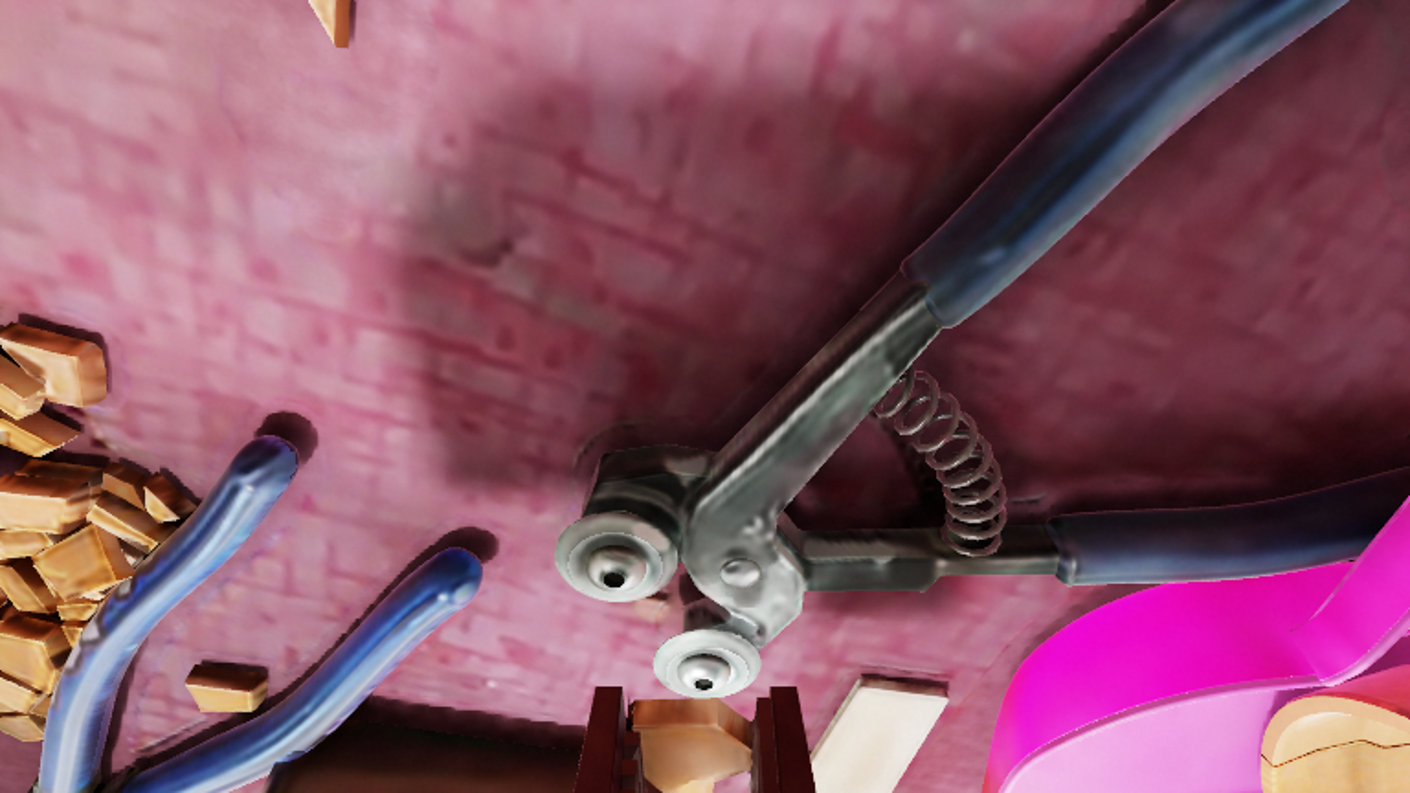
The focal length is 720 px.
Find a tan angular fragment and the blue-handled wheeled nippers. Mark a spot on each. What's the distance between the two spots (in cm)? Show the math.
Tan angular fragment: at (54, 353), depth: about 11.7 cm
Blue-handled wheeled nippers: at (994, 234), depth: about 9.9 cm
Gap in the image plane: about 14.6 cm
Depth gap = 11.7 - 9.9 = 1.8 cm
Distance = sqrt(gap in the image plane^2 + depth gap^2) = sqrt(14.6^2 + 1.8^2) = 14.7 cm
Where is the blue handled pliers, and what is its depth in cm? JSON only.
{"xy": [226, 531], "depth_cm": 12.8}
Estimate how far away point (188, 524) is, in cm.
13.0
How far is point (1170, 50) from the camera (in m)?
0.086
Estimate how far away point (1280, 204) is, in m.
0.110
